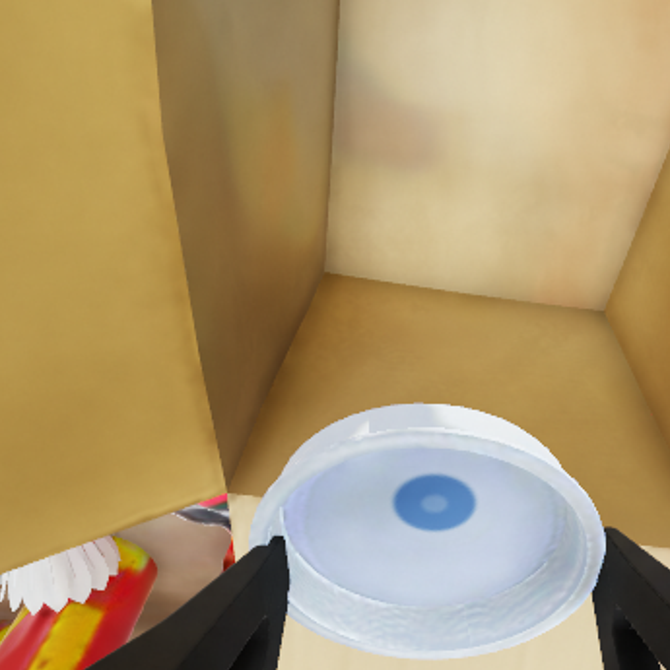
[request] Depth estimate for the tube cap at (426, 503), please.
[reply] 112 mm
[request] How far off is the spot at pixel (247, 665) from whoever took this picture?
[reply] 100 mm
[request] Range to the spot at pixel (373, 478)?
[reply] 111 mm
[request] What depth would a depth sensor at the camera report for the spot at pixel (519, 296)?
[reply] 270 mm
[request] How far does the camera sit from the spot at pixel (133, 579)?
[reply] 398 mm
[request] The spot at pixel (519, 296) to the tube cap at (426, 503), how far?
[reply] 179 mm
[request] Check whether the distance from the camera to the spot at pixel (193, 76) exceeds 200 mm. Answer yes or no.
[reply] No
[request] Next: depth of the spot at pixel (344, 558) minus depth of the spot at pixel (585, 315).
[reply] -138 mm
